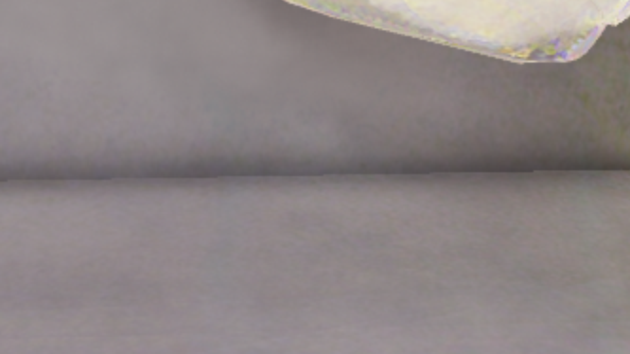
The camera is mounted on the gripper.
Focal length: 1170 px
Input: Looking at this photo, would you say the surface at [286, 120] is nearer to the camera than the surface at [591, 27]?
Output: No
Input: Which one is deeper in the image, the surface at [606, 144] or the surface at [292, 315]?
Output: The surface at [606, 144] is more distant.
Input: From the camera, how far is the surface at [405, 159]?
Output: Approximately 30.5 centimetres.
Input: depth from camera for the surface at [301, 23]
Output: Somewhere near 29.2 centimetres.
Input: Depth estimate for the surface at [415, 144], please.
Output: Roughly 30.4 centimetres from the viewpoint.
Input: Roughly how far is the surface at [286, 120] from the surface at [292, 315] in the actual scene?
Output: Straight line: 8.0 centimetres.
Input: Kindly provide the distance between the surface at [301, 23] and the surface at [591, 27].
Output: roughly 7.9 centimetres
